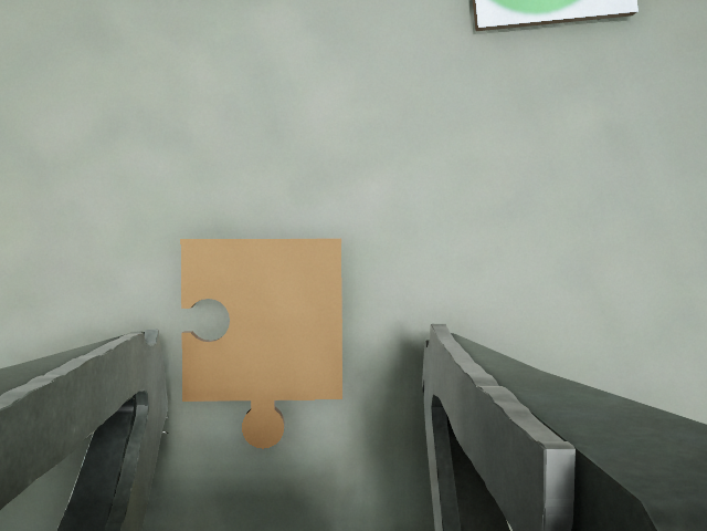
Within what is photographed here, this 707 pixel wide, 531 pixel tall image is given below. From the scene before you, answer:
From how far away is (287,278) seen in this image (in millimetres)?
128

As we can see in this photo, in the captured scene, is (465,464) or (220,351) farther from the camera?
(220,351)

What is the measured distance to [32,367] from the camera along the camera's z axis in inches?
3.32

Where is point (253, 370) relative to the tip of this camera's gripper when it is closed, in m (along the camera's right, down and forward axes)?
(-0.008, 0.003, 0.007)

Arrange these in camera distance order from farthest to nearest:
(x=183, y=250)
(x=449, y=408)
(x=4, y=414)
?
(x=183, y=250) > (x=449, y=408) > (x=4, y=414)

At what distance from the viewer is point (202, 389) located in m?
0.128

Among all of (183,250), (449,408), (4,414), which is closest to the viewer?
(4,414)

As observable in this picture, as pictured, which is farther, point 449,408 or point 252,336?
point 252,336

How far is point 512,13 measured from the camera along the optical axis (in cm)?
12.8

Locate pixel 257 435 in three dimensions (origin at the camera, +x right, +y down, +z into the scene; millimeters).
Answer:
(-18, 32, 128)

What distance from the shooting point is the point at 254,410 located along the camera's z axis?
128 millimetres

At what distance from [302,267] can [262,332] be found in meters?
0.014

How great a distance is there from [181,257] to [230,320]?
15mm

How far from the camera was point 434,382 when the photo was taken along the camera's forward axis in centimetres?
10.6

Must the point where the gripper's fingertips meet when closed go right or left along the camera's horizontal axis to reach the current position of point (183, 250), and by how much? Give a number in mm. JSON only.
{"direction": "left", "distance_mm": 21}

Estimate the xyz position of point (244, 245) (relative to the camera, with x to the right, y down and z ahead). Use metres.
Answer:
(-0.020, -0.004, 0.128)

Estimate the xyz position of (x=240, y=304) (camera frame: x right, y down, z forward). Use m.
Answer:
(-0.021, 0.007, 0.128)

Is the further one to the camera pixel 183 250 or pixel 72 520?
pixel 183 250

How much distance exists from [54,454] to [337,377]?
6.0 centimetres

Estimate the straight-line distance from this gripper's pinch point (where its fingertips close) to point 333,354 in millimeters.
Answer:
10

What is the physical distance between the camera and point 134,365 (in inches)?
4.07

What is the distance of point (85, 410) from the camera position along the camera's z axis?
0.085 meters

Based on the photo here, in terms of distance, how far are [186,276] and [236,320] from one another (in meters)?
0.013

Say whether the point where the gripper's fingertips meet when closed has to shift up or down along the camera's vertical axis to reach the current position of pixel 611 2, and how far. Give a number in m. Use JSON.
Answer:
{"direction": "up", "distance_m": 0.066}

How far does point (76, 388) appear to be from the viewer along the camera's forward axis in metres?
0.082

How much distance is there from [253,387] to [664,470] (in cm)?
8.9

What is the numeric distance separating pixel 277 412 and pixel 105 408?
4.2 cm
